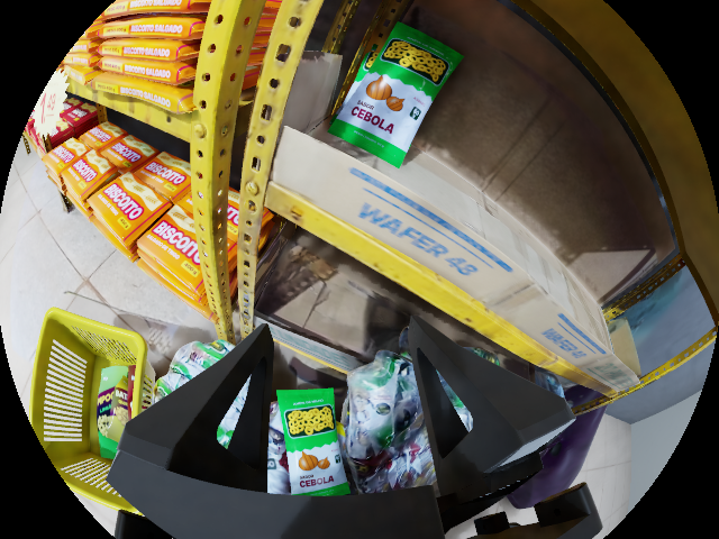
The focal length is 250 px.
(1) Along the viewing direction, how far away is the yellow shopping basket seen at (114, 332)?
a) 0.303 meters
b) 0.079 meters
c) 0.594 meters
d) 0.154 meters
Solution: a
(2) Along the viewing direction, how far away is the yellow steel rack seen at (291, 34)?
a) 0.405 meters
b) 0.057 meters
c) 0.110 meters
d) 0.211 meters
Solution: c
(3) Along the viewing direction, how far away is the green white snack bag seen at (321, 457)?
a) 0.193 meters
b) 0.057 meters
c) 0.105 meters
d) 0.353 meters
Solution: d
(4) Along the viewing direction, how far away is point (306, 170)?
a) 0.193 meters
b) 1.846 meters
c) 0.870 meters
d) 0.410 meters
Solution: a
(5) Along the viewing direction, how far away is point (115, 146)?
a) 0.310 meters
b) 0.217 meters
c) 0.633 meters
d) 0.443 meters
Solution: d
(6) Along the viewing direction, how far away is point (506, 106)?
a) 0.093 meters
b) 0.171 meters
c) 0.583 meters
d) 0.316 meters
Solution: d
